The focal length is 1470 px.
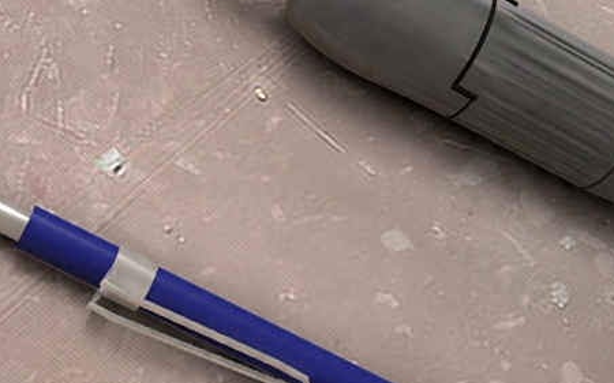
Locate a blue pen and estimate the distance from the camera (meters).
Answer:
[138,277], 0.271 meters

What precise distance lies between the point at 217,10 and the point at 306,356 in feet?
0.277

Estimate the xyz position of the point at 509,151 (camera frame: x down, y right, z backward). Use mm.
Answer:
(-9, 46, -337)

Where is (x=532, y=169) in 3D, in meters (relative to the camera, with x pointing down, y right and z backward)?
(-0.005, 0.051, -0.337)

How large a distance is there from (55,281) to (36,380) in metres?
0.021

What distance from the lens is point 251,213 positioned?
29.9cm

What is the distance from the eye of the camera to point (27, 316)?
26.8cm

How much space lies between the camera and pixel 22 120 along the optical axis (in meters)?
0.287

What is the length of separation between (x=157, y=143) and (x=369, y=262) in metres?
0.050

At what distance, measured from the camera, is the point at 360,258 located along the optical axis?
0.306m

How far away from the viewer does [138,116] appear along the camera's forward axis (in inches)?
11.76

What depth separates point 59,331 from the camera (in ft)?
0.882

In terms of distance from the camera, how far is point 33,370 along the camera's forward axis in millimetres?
263

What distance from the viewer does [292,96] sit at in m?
0.318
